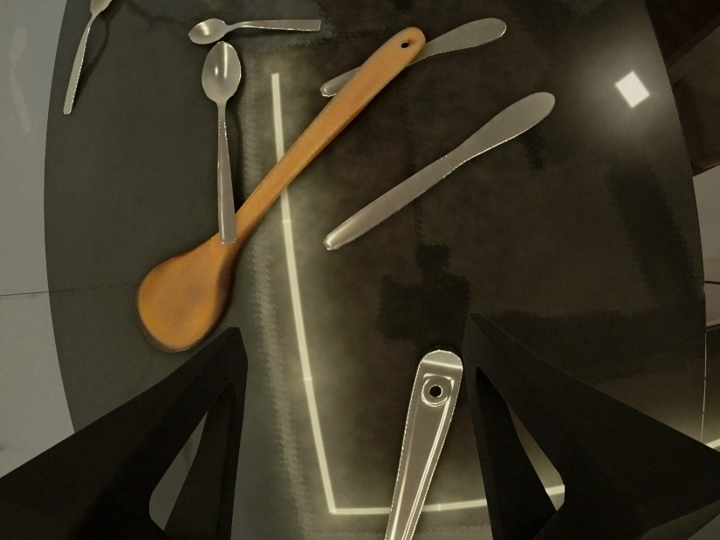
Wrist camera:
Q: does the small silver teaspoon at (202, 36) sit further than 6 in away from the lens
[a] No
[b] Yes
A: b
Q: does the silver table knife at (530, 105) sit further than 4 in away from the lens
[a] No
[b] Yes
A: b
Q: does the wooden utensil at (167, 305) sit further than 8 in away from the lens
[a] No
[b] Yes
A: b
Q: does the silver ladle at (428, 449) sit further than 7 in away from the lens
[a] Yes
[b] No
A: a
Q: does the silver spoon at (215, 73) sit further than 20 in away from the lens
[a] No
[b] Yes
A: a
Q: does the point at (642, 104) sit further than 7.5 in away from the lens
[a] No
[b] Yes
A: b
